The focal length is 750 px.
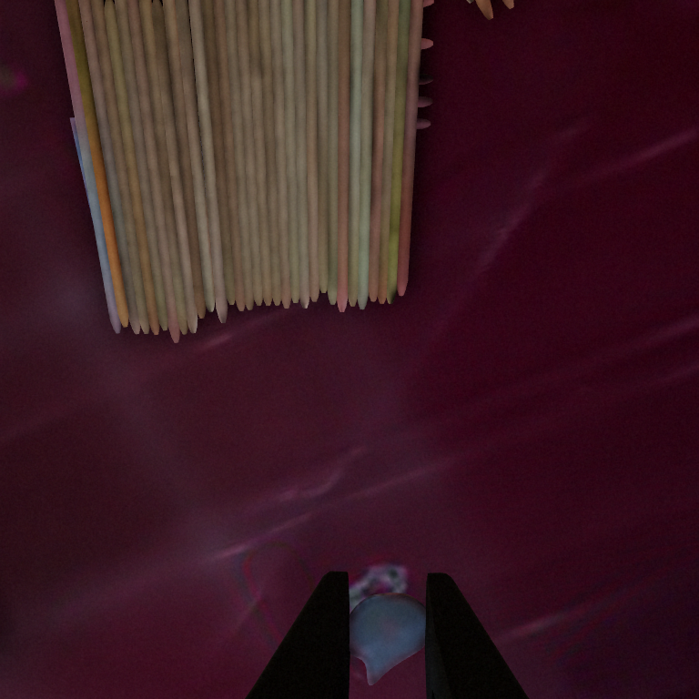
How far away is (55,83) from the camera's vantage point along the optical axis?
132 mm

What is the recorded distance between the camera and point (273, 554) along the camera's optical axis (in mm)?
156

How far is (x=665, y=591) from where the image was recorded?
0.511 feet

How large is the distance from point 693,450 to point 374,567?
0.068m

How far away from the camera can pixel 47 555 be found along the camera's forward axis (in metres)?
0.158

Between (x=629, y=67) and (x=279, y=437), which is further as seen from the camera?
(x=279, y=437)

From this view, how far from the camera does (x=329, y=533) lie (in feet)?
0.506

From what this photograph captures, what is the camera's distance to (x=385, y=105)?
0.419ft

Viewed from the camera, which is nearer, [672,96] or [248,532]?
[672,96]

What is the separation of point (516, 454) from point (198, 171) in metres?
0.081

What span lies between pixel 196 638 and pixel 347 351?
72 millimetres

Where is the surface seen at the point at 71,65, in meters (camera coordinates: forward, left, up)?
(0.127, 0.047, 0.048)

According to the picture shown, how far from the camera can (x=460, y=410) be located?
14.6 centimetres

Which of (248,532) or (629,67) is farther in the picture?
(248,532)

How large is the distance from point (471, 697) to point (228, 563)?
0.093 meters

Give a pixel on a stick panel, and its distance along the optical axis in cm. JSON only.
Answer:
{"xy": [165, 201], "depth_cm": 13.3}

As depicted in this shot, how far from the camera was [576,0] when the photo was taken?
126mm

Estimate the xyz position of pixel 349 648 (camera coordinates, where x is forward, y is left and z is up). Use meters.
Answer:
(0.108, 0.000, -0.043)
